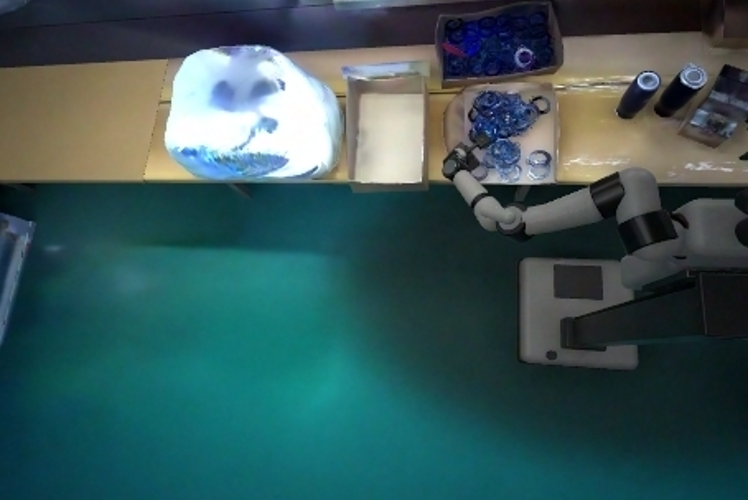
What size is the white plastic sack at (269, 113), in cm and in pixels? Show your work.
Actual span ~ 60.7 cm
Edges: (169, 113), (342, 113)
Span in the image = 342 - 169 = 173 px
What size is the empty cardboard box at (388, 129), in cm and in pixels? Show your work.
Actual span ~ 48.9 cm
Edges: (385, 62), (392, 191)
Span in the image = sqrt((392 - 385)**2 + (191 - 62)**2) = 129 px
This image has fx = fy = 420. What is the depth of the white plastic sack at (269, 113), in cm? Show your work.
Distance = focal length * actual span / span in the image = 420 * 60.7 / 173 = 147.4 cm
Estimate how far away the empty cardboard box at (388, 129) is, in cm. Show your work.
Distance = focal length * actual span / span in the image = 420 * 48.9 / 129 = 159.2 cm
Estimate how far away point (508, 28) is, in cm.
154.6
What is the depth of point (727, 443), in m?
1.803
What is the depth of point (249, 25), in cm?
183.3
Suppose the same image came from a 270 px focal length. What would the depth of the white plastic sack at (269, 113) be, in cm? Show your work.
Distance = focal length * actual span / span in the image = 270 * 60.7 / 173 = 94.7 cm
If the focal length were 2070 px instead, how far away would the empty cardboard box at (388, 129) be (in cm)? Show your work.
Distance = focal length * actual span / span in the image = 2070 * 48.9 / 129 = 784.7 cm
